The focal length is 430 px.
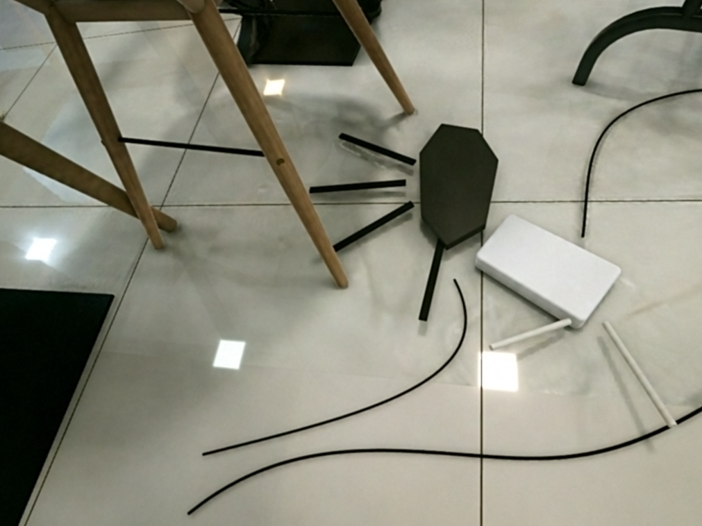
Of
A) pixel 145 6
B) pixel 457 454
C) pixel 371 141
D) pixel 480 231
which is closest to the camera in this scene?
pixel 145 6

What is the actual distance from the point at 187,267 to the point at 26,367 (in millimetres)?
302

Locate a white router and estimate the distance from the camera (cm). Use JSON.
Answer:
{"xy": [529, 252], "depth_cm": 59.0}

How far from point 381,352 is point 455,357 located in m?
0.101

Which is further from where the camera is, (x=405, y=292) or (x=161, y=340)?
(x=161, y=340)

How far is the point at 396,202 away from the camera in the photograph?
721 millimetres

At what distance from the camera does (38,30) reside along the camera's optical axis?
4.390 feet

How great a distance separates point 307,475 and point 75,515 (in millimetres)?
331

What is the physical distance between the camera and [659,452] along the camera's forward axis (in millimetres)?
476

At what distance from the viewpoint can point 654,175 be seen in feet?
2.109

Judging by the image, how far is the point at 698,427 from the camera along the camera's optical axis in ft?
1.574

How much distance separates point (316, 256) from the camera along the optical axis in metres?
0.703

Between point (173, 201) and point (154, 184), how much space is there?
75mm

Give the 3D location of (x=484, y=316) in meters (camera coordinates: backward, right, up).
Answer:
(-0.594, 0.186, -0.075)

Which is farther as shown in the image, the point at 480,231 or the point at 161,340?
the point at 161,340

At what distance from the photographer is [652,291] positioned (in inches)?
22.12

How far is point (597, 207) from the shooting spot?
0.638 m

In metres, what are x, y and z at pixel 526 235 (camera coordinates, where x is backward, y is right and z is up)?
(-0.604, 0.249, 0.039)

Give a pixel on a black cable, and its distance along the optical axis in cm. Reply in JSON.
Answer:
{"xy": [595, 452], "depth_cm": 48.6}
